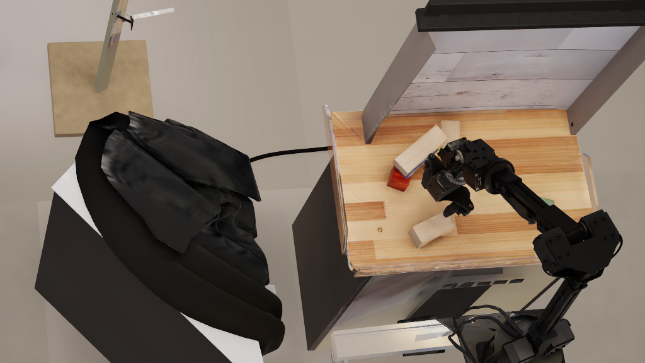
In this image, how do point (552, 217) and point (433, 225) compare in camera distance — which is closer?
point (552, 217)

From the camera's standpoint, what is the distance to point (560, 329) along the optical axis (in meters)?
2.437

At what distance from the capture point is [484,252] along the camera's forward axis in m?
2.668

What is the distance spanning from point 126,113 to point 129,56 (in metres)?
0.113

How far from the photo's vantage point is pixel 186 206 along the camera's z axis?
2.575 m

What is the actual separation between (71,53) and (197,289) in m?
0.804

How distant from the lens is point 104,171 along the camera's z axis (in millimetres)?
2589

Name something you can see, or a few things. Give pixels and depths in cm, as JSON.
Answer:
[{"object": "black jacket", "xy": [143, 213], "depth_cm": 256.0}, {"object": "red cube", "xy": [395, 182], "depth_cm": 265.0}, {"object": "wooden plank", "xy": [414, 157], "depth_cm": 261.6}]

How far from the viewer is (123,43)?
3.232m

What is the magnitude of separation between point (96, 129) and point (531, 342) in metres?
0.723

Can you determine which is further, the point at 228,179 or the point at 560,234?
the point at 228,179

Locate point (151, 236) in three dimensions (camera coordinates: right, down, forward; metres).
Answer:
(-0.250, 0.080, 2.575)

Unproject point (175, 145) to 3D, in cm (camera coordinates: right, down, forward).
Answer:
(-21.8, -5.3, 261.4)

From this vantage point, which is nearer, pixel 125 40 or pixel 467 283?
pixel 467 283

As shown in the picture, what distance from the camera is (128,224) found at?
2.579 meters

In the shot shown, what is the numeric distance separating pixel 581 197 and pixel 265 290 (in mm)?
530

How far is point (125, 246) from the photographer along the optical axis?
2574 mm

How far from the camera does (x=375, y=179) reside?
2.671 meters
